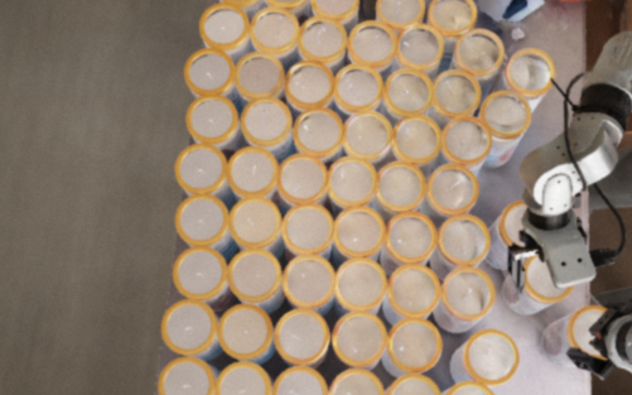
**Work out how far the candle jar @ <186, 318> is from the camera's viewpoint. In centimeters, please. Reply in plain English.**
In this image, the depth of the candle jar @ <186, 318> is roughly 105.1cm.

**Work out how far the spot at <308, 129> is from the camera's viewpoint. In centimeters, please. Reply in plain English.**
In this image, the depth of the spot at <308, 129> is roughly 111.3cm.

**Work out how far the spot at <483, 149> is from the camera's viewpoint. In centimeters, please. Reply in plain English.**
In this image, the depth of the spot at <483, 149> is roughly 110.1cm.

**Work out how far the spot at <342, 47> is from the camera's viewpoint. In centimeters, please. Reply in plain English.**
In this image, the depth of the spot at <342, 47> is roughly 111.7cm.

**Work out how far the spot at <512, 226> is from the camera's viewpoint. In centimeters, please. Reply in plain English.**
In this image, the depth of the spot at <512, 226> is roughly 107.2cm.

